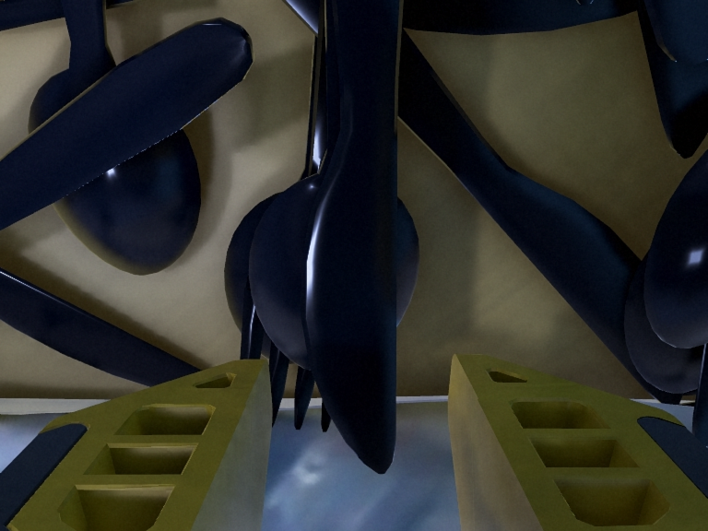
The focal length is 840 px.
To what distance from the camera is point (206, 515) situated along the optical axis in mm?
92

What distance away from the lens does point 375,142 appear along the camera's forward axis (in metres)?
0.129

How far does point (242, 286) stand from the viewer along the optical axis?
0.170 m

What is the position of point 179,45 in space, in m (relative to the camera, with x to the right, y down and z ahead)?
(-0.026, -0.033, 0.125)

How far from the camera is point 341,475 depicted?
0.583ft

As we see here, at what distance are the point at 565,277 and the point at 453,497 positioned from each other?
5.2 centimetres

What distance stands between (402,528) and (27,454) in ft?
0.310

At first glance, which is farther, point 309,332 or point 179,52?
point 309,332

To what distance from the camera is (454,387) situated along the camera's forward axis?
0.136 m

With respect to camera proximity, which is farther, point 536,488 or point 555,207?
point 555,207

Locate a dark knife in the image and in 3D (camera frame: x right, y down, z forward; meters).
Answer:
(96, 344), at (-0.056, 0.017, 0.183)

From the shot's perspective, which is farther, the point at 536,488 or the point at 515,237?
the point at 515,237

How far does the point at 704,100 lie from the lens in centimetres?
14.0

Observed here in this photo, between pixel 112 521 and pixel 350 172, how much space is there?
63 millimetres

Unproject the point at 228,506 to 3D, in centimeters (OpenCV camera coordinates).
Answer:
(-1.6, 3.0, 10.4)

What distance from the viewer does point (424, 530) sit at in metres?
0.175

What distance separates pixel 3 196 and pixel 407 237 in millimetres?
72

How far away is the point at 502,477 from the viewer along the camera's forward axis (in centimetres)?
10.1
